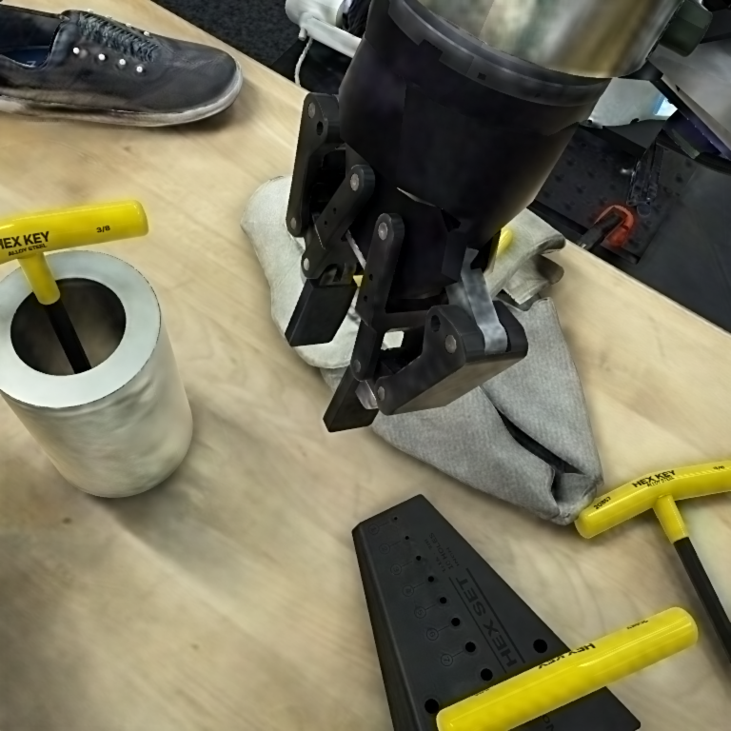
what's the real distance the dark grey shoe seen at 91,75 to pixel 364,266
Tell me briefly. approx 484 millimetres
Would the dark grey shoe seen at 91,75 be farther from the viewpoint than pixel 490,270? Yes.
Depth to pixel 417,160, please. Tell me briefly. I'd estimate 252 millimetres.
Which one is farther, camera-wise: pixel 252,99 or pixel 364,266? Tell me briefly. The farther one is pixel 252,99.
